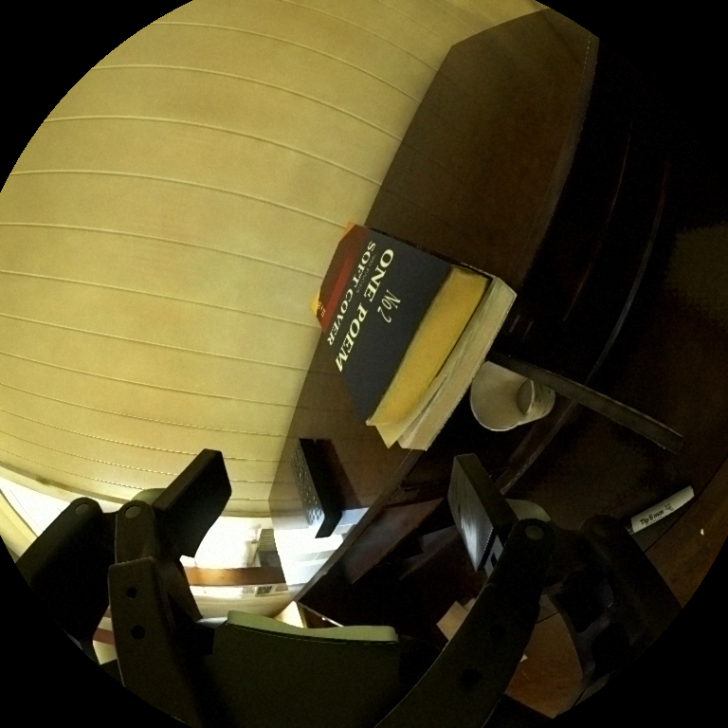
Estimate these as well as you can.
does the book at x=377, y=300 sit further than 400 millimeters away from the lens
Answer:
nope
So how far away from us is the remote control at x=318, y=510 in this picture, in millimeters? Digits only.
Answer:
282
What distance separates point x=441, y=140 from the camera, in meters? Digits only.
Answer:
0.225
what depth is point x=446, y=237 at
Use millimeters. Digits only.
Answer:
208
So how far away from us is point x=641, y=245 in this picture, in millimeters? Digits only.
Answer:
211
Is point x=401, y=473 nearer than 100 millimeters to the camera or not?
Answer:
nope
